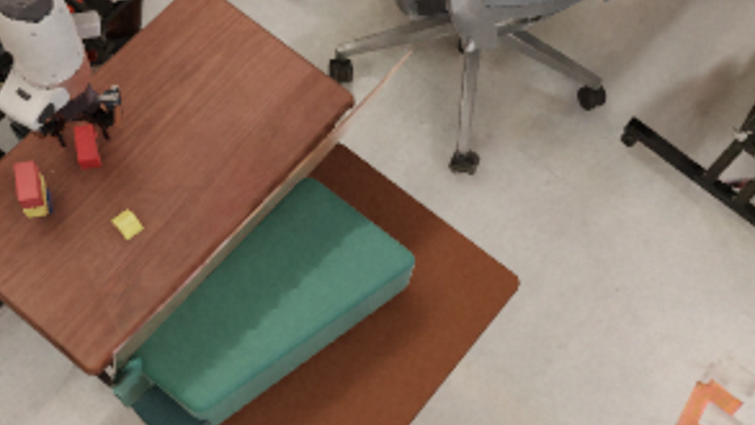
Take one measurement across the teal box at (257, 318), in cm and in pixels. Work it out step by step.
True size ≈ 19.5 cm
Edge pixels: (211, 273), (301, 362)
Size in the image = sqrt((301 - 211)^2 + (362 - 273)^2) = 127 px
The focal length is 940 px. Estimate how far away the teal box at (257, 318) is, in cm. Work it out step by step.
Distance from the camera = focal length * true size / size in the image = 940 * 19.5 / 127 = 144.3 cm
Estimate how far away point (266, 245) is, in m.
1.414
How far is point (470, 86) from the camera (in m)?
2.246
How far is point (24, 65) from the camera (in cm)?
117.2
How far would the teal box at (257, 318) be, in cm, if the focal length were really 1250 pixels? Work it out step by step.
Distance from the camera = focal length * true size / size in the image = 1250 * 19.5 / 127 = 191.9 cm
